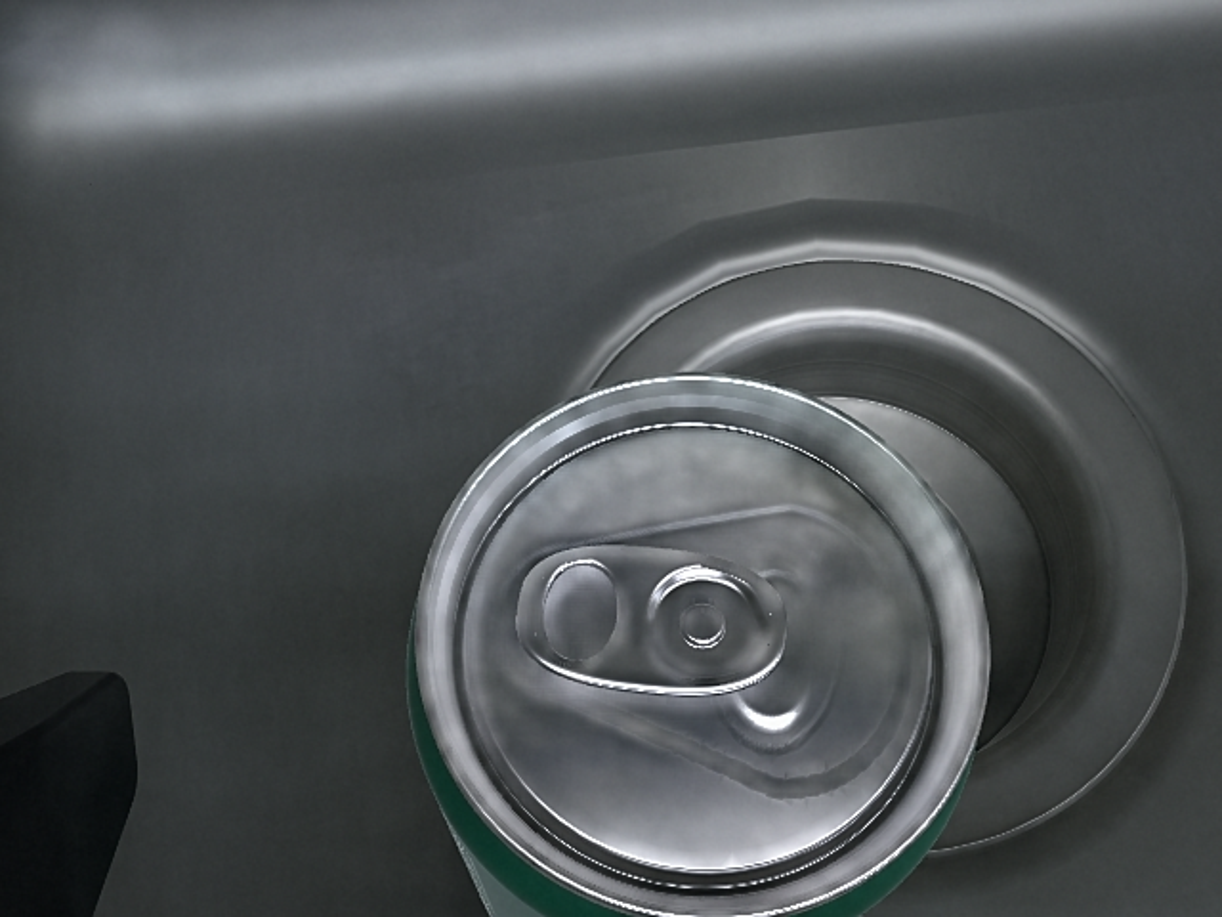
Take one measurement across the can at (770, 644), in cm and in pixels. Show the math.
True size: about 5.4 cm
Edges: (407, 644), (990, 644)
Apparent size = 990 - 407 = 583 px
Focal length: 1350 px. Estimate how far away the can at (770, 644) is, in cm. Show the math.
Depth = focal length * true size / apparent size = 1350 * 5.4 / 583 = 12.5 cm
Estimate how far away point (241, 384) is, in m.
0.25
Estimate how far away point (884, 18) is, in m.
0.27
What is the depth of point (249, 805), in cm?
21.9
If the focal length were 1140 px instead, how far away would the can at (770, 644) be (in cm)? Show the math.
Depth = focal length * true size / apparent size = 1140 * 5.4 / 583 = 10.6 cm
